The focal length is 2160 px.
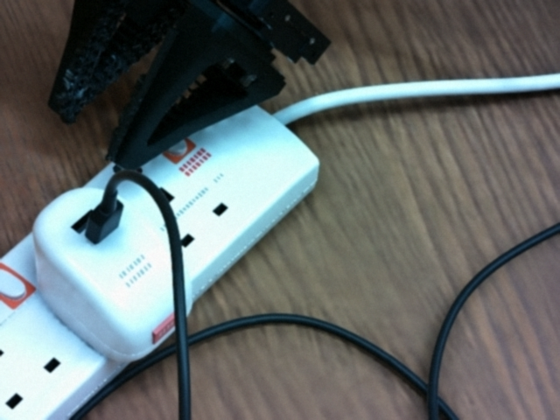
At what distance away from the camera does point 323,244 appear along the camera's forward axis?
97.5 centimetres

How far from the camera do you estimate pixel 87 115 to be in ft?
3.270

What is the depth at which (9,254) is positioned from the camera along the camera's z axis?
92.3cm

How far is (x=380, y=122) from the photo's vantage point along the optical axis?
3.336 ft

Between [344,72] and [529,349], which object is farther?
[344,72]

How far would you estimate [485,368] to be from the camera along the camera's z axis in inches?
37.40

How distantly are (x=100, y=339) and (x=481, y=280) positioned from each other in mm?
185

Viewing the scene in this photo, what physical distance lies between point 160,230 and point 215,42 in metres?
0.082

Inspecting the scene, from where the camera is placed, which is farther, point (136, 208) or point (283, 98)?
point (283, 98)

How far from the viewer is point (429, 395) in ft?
3.042

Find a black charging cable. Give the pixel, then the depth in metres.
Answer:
(180, 337), 0.750 metres

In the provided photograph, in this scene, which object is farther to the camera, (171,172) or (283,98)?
(283,98)

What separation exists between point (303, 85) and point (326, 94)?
0.029 meters

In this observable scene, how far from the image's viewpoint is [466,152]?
101.4cm

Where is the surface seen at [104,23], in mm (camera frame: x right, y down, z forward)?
(-76, -81, 930)

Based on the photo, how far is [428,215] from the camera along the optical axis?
99.1cm

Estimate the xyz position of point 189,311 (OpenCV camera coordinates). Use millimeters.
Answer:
(-38, 43, 912)
